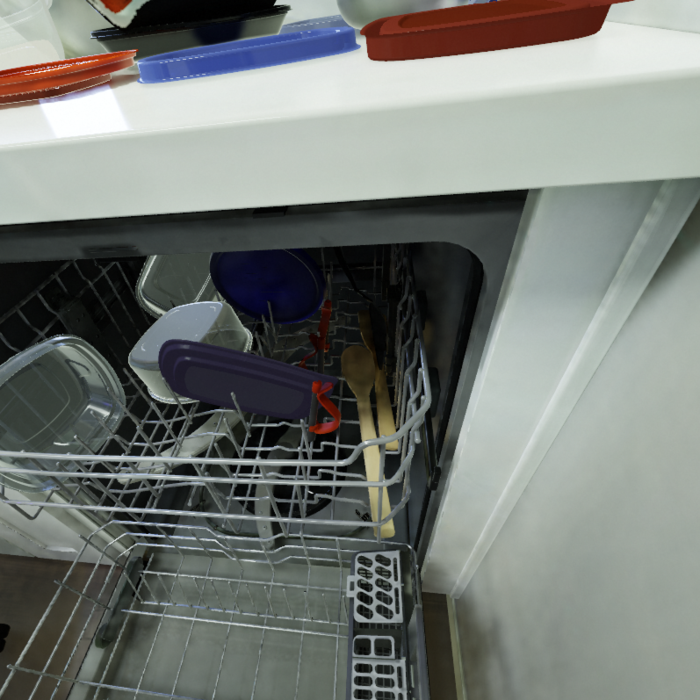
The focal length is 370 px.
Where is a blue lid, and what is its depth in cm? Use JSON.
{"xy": [184, 68], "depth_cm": 26.9}
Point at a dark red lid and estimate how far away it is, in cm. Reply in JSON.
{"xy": [523, 31], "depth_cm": 20.5}
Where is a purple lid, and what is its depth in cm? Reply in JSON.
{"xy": [207, 369], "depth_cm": 42.2}
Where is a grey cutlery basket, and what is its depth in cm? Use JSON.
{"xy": [386, 643], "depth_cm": 52.2}
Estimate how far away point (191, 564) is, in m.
0.78
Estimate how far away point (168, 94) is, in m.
0.25
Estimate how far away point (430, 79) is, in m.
0.18
